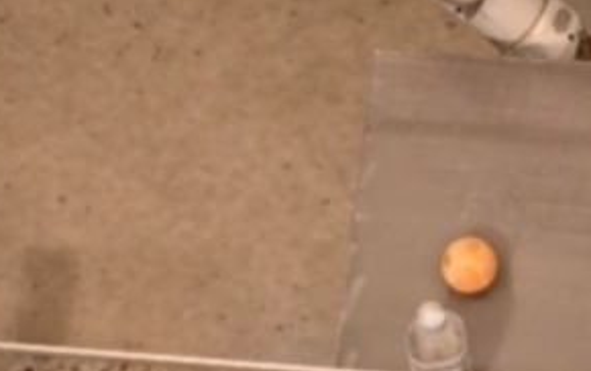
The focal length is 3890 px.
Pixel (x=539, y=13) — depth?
4.29 meters, roughly.
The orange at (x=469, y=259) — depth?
4.05 meters, roughly.
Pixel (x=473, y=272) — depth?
4.06 meters, roughly.
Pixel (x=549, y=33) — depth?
4.29 meters, roughly.
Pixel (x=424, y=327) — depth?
3.87 meters, roughly.
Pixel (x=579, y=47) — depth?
4.31 meters, roughly.
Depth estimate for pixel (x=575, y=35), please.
Depth: 4.30 meters.
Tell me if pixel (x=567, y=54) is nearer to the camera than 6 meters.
Yep
